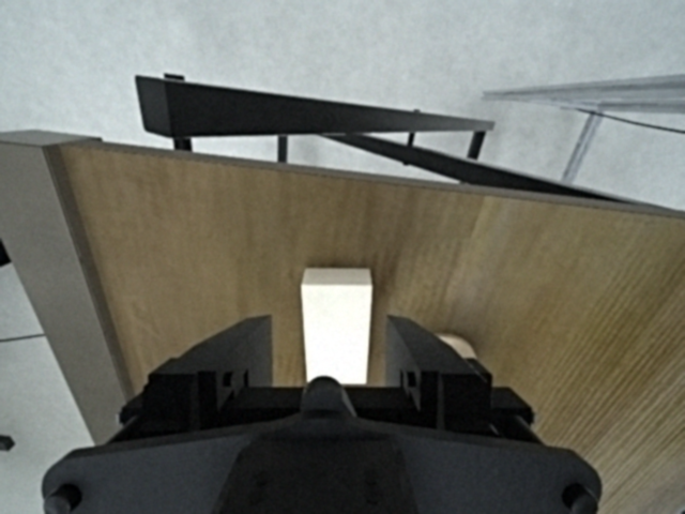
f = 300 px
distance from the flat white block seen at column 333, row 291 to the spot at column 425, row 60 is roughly 78 centimeters
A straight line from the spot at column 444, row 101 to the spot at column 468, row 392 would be 83 centimeters long.
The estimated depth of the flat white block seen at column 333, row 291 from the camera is 13 centimeters.
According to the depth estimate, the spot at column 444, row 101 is 74 centimeters from the camera.
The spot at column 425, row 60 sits 70 centimeters from the camera.
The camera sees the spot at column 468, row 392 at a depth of 6 centimeters.
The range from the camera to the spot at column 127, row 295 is 15 centimeters.
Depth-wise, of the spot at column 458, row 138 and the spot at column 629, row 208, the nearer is the spot at column 629, row 208.
